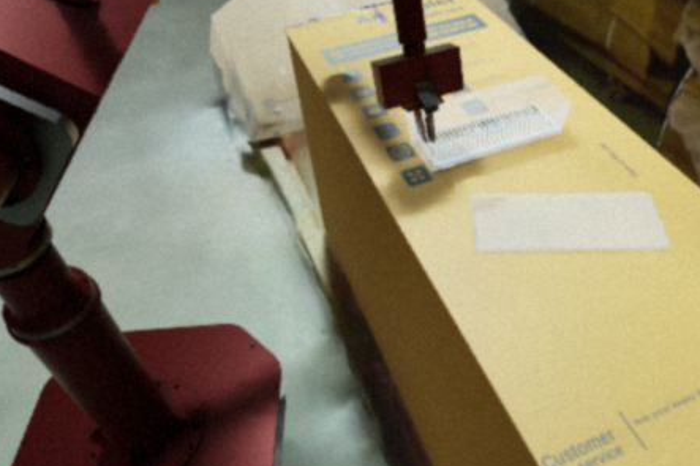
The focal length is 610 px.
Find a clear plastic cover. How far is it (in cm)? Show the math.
Pixel: (594, 220)
Edges: (472, 222), (660, 220)
Apparent span = √((660 − 472)² + (222 − 220)²) = 188 px
Real span ≈ 28.9 cm
Distance from the camera = focal length × real span ÷ apparent span = 610 × 28.9 ÷ 188 = 93.8 cm
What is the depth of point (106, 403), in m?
1.114
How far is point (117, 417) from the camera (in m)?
1.152
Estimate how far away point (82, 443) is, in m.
1.323
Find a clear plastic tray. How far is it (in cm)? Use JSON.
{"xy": [508, 133], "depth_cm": 105.5}
